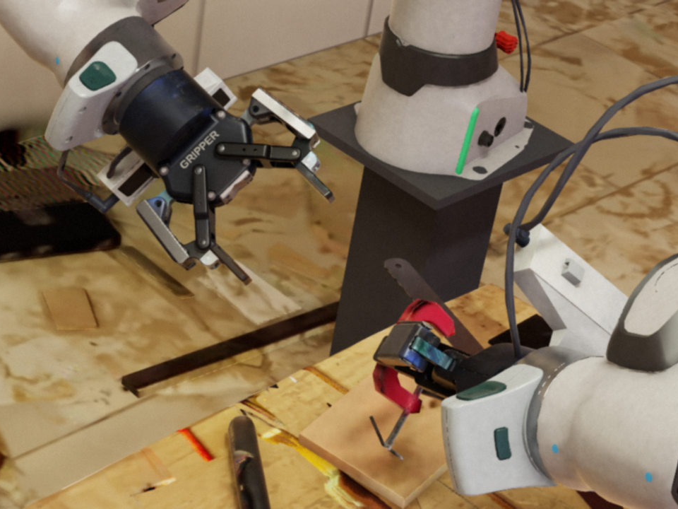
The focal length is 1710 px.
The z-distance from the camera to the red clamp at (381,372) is 1.29 m.
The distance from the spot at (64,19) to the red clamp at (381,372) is 0.38 m.
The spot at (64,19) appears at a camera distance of 1.35 m.
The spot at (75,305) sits 2.46 m from the camera.
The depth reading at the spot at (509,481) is 1.10 m.
